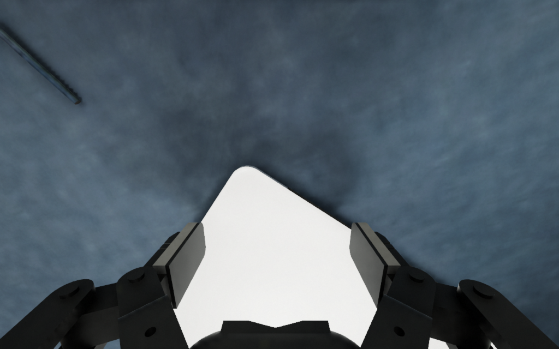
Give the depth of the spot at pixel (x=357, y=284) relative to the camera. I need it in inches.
5.9 inches

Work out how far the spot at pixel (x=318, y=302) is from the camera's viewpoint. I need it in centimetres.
15.7 centimetres

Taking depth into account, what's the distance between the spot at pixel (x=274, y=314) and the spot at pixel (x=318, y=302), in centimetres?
3.6 centimetres

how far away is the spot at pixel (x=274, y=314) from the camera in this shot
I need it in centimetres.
16.1 centimetres

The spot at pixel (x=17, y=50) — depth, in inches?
4.2 inches

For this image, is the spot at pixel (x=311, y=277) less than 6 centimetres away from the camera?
nope

